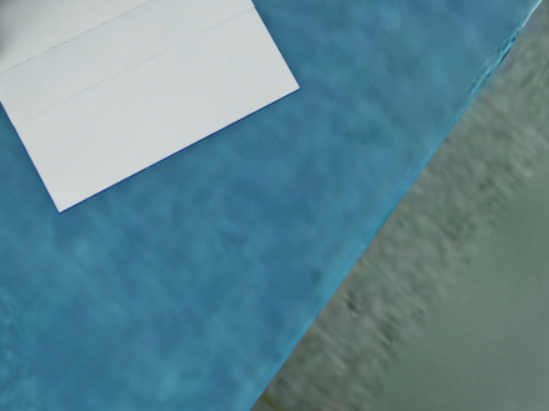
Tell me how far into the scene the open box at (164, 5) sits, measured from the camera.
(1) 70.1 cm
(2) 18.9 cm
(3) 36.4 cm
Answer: 1
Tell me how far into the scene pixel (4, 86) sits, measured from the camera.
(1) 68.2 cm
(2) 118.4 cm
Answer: 1
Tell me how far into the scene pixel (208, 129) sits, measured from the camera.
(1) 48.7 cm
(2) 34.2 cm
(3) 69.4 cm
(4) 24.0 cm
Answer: 3
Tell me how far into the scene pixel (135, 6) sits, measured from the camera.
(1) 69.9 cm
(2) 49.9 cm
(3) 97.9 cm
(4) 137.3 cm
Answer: 1
